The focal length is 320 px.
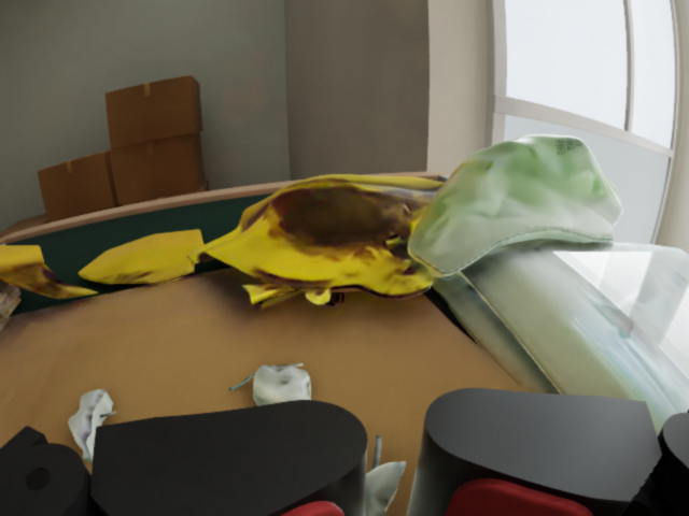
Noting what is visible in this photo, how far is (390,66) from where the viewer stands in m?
0.793

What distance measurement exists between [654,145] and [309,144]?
2.040 metres

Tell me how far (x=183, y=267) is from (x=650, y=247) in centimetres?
44.1

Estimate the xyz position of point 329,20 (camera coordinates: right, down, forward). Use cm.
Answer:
(-6.6, -107.9, 117.6)

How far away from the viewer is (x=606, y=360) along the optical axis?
0.103 m

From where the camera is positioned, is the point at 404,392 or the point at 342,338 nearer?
the point at 404,392

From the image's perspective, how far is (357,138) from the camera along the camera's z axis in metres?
1.124

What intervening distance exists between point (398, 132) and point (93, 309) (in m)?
0.822

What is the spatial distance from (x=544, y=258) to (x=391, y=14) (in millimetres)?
859

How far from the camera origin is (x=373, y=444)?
115 millimetres

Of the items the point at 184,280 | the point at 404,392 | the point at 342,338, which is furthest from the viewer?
the point at 184,280

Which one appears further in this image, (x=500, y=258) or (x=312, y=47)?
(x=312, y=47)

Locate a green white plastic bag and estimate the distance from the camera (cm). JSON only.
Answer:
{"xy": [489, 202], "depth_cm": 22.1}

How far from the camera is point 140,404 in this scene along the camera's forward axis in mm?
126

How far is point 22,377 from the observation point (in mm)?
121

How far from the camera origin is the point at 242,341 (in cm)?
17.7

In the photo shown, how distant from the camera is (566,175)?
10.17 inches

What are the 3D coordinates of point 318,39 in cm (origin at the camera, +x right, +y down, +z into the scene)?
(-13.7, -113.6, 138.6)
